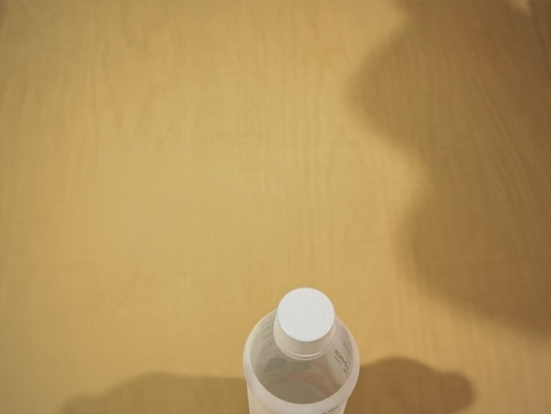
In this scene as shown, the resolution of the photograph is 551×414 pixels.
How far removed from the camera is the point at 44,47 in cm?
72.6

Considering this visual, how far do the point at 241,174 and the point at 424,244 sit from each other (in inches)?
7.15

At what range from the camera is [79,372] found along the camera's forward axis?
0.530 meters

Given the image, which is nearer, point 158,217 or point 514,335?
point 514,335

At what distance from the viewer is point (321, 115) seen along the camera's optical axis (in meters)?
0.676

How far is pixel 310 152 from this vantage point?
650 mm

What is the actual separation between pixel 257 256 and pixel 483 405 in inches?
8.69

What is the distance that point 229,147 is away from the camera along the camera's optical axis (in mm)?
653

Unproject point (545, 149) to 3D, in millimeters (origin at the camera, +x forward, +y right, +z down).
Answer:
(654, 264, -56)

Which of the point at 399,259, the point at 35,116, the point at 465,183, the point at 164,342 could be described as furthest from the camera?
the point at 35,116

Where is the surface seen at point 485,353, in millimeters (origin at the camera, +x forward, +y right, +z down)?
(540, 170, 119)

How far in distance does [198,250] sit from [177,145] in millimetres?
120

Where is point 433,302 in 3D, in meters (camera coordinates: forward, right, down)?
(0.565, 0.134, 0.081)

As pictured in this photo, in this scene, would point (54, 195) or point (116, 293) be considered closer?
point (116, 293)

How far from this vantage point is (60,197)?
0.620 meters

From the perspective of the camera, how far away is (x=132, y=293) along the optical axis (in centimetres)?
56.8

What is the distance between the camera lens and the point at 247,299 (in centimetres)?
56.5

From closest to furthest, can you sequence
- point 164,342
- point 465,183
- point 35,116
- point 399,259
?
point 164,342 → point 399,259 → point 465,183 → point 35,116

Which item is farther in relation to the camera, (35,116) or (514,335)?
(35,116)

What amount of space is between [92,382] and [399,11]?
1.691ft

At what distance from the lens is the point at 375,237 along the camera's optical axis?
59.9 cm

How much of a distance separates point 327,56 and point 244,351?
1.380 feet

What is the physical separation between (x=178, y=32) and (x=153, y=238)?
26.3cm
